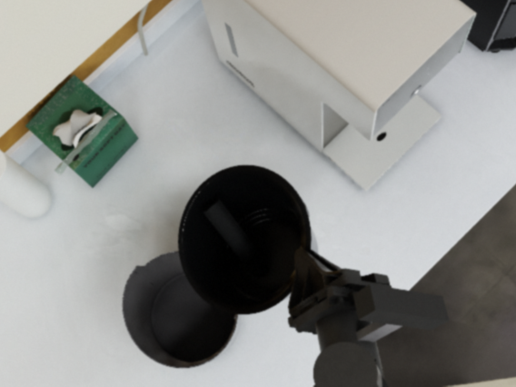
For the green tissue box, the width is 0.16 m.
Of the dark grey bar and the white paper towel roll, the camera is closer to the dark grey bar.
